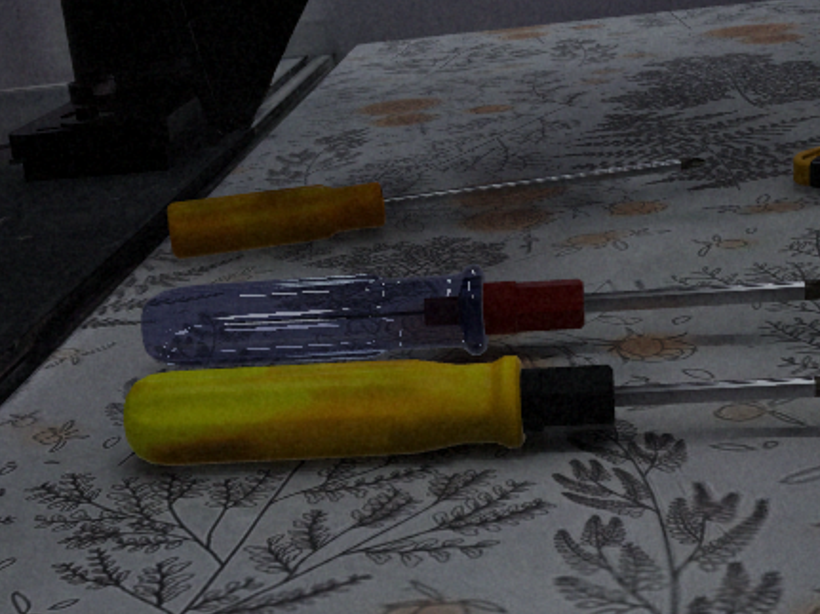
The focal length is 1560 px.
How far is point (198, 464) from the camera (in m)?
0.32
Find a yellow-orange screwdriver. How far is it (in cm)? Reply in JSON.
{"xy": [328, 206], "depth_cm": 48.7}
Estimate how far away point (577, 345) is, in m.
0.36
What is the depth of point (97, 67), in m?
0.71
